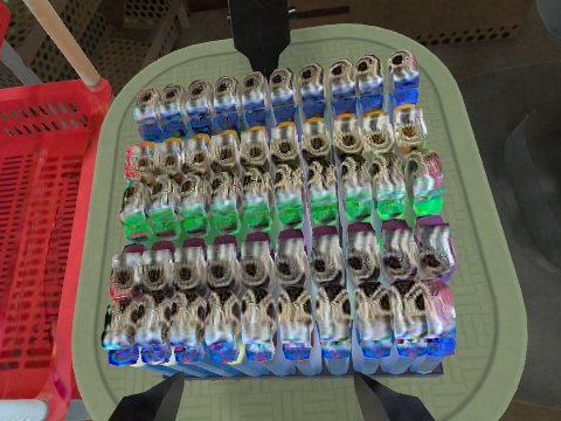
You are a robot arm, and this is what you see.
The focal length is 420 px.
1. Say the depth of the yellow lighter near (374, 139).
16.4 centimeters.
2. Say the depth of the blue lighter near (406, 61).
17.7 centimeters.
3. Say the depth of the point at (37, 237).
62.9 centimeters.
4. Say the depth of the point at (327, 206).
16.1 centimeters.
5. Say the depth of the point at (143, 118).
18.9 centimeters.
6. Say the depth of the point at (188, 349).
14.6 centimeters.
